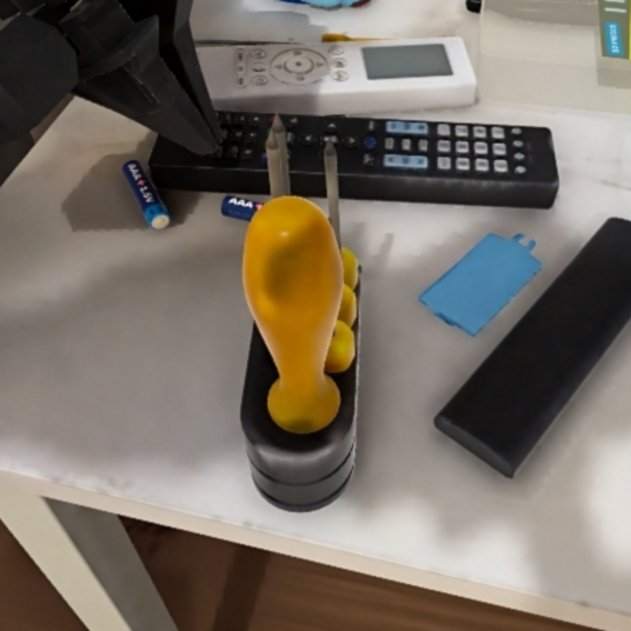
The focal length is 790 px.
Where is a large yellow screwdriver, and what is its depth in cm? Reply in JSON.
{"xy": [290, 274], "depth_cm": 20.9}
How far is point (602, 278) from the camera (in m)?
0.37
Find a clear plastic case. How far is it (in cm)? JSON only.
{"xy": [521, 39], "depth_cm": 45.8}
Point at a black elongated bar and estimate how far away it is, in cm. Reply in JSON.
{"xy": [525, 361], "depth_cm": 33.6}
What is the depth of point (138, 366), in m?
0.34
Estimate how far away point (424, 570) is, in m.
0.29
